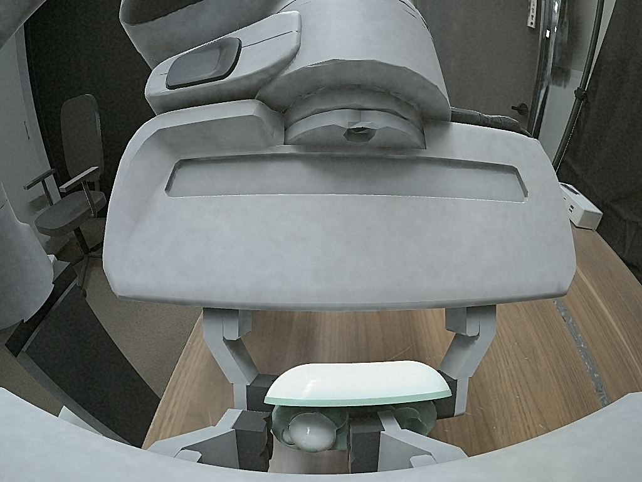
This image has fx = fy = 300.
Depth of the spot at pixel x=603, y=228 from the viewer? Use a full sentence. Answer: The distance from the camera to the spot at pixel x=603, y=228 is 477 mm.
How much further away from here is the spot at pixel x=143, y=361 than the spot at pixel x=222, y=194? Use a full sentence. Answer: The depth of the spot at pixel x=143, y=361 exceeds that of the spot at pixel x=222, y=194 by 1053 mm.
the spot at pixel x=454, y=120 further from lens than the spot at pixel x=175, y=310 Answer: No.
Is the spot at pixel x=33, y=292 located more distant from the camera compared to the spot at pixel x=583, y=150? Answer: No.
Distance between the spot at pixel x=454, y=120 and the spot at pixel x=583, y=150 please
Use a full sentence. Answer: The estimated distance from the spot at pixel x=583, y=150 to the spot at pixel x=454, y=120 is 807 mm.
Tell me how far it is between the spot at pixel x=175, y=310 and the spot at pixel x=33, y=292. Use a full sentence. Answer: Between the spot at pixel x=175, y=310 and the spot at pixel x=33, y=292, the distance is 1269 mm.
